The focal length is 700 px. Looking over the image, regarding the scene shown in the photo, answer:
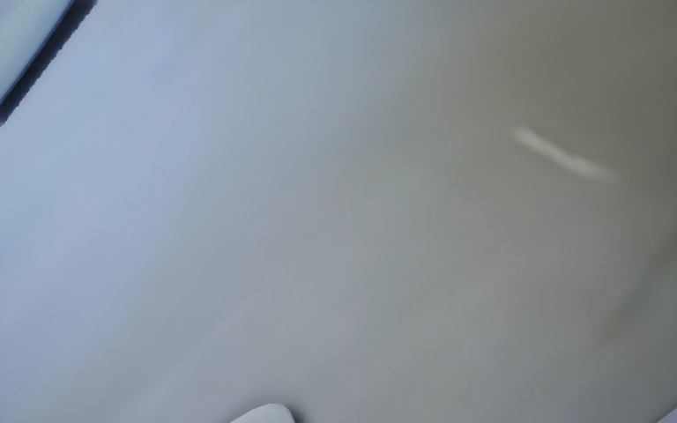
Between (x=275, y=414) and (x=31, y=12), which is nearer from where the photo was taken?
(x=275, y=414)

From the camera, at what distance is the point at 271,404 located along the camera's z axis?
0.786 ft

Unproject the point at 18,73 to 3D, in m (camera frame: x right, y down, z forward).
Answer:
(-0.124, -0.053, 0.271)

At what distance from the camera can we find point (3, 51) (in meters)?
0.27

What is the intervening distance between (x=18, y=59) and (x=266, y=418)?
16.6cm

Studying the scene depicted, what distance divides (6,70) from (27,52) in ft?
0.04

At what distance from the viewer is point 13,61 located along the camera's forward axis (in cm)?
27.2

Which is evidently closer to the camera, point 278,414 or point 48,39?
point 278,414

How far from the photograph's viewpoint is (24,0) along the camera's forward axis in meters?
0.28

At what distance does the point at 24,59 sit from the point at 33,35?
0.033 feet

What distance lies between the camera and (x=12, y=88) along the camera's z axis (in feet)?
0.89

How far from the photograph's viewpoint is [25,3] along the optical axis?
27.7 centimetres

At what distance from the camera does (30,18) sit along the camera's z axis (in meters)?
0.27

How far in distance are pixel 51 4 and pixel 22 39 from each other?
1.7 centimetres

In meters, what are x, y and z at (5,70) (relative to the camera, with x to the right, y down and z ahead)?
(-0.129, -0.055, 0.271)

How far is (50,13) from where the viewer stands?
273 mm

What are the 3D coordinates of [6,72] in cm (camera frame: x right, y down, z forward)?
(-12.8, -5.4, 27.1)

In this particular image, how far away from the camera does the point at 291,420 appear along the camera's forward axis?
9.35 inches

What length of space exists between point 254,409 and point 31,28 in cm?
16.9

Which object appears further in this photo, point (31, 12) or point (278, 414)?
point (31, 12)

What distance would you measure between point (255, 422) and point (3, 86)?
0.525 ft
